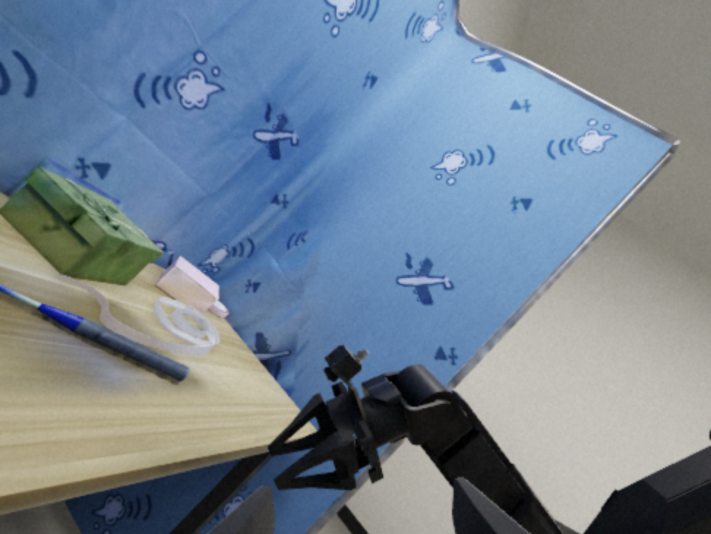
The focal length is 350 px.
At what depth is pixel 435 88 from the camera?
1.175 m

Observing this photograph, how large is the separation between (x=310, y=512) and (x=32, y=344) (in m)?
0.693

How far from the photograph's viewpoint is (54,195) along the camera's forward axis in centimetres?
60.3

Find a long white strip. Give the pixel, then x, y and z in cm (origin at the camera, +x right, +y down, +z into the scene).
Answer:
(177, 313), at (-36.7, 11.0, 75.7)

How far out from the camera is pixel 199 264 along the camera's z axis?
108.5cm

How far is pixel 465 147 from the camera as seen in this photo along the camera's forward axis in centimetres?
105.1

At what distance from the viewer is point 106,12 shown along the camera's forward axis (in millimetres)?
644

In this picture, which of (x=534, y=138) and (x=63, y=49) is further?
(x=534, y=138)

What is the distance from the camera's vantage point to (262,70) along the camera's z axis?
87.3 cm

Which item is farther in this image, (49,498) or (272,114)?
(272,114)

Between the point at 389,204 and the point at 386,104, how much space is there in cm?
36.2

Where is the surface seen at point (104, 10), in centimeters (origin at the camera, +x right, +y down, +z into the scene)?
(-39.2, -39.5, 64.2)

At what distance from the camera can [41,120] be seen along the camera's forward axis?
2.168ft

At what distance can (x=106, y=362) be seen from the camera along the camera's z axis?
0.481 meters

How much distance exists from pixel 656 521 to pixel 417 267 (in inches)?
27.08

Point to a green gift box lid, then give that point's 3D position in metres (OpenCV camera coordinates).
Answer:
[85,215], at (-0.419, -0.070, 0.595)

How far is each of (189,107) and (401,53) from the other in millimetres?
665

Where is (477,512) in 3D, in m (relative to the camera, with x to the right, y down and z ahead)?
(0.028, 0.056, 0.071)

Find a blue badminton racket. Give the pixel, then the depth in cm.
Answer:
(139, 356), 52.1 cm

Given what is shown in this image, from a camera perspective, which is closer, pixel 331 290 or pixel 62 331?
pixel 62 331
